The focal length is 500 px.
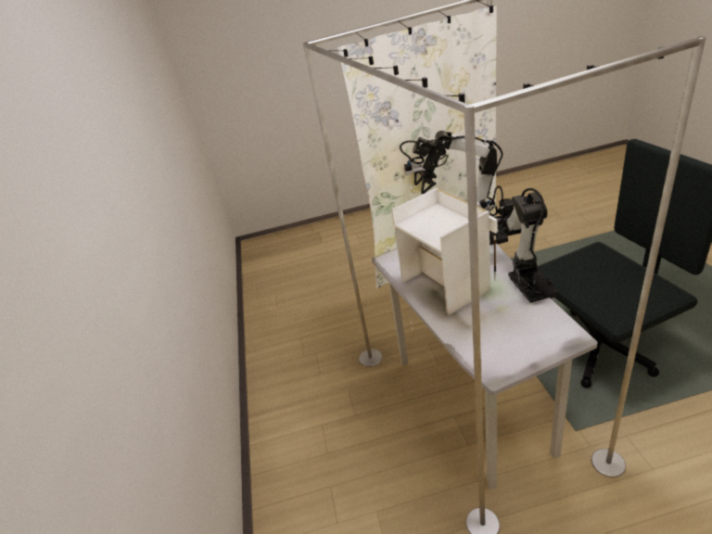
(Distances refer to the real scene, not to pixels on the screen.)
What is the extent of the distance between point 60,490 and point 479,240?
5.145ft

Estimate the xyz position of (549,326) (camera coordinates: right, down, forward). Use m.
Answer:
(0.748, 0.231, 1.930)

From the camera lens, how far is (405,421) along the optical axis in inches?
101.09

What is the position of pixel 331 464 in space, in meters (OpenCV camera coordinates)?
(-0.120, 0.965, 2.432)

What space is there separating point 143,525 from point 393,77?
134.6 centimetres

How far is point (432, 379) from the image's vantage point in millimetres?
2762

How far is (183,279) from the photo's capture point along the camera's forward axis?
2277mm

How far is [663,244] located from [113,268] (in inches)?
93.88

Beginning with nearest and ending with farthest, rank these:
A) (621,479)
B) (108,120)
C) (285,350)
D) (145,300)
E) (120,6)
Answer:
1. (145,300)
2. (108,120)
3. (621,479)
4. (120,6)
5. (285,350)

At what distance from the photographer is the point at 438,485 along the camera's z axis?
225.9cm

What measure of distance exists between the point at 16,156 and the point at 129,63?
4.618 ft

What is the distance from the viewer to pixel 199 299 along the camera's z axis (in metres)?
2.489

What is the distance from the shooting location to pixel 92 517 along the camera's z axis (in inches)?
41.74

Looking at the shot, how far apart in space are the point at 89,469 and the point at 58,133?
0.895 meters

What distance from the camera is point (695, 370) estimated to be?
2.527m

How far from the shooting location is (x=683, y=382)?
8.139 ft

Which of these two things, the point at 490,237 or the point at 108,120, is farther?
the point at 490,237

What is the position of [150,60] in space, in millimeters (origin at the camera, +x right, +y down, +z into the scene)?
(-1150, -1156, 2794)

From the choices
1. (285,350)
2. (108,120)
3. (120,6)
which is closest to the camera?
(108,120)

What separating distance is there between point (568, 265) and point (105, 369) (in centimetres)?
223.1

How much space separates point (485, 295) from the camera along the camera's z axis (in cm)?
214.1

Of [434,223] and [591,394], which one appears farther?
[591,394]

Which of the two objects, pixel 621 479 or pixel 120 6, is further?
pixel 120 6
